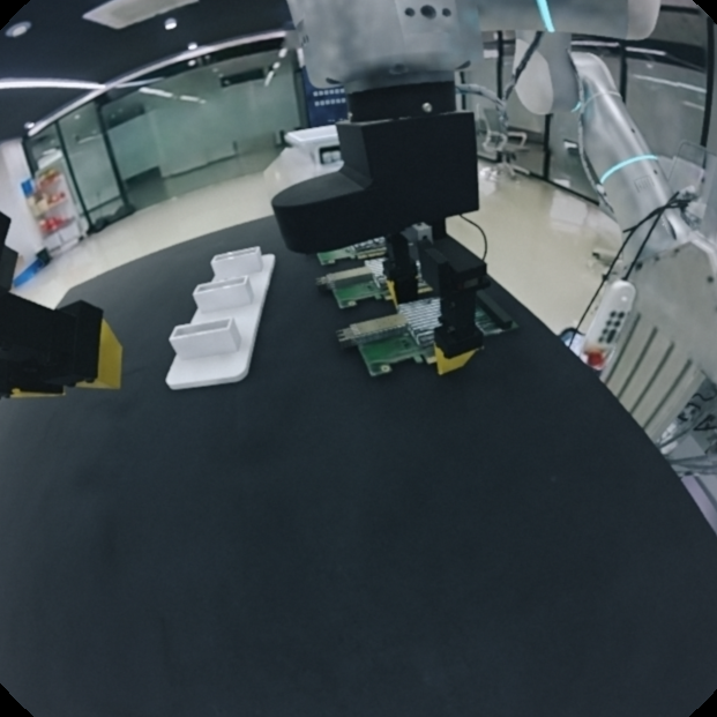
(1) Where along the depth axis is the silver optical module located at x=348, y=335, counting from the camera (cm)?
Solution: 27 centimeters
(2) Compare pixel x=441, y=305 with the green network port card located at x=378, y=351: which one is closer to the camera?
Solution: pixel x=441, y=305
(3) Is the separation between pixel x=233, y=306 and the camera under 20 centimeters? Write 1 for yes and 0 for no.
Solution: 0
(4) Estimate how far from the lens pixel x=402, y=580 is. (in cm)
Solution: 15 centimeters
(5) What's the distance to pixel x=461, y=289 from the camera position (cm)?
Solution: 17 centimeters
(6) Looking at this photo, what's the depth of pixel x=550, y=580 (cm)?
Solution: 13 centimeters
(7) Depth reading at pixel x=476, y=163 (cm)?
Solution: 16 centimeters
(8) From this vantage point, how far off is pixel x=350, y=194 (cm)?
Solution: 15 centimeters
